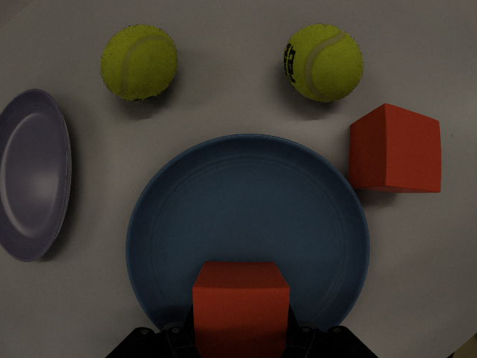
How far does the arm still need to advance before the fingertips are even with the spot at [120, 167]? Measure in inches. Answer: 1.0 in
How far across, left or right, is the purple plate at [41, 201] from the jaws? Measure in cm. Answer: 22.5 cm left
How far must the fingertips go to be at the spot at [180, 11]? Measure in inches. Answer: 12.0 in
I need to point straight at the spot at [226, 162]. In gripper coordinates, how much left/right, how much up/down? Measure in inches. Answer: 0.5 in left, 4.8 in up
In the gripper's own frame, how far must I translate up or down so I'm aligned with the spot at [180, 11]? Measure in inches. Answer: 11.7 in up
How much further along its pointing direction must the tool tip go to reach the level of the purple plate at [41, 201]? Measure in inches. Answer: 0.8 in
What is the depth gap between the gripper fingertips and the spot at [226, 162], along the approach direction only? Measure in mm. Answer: 16 mm
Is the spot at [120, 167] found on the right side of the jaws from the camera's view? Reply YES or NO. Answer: NO
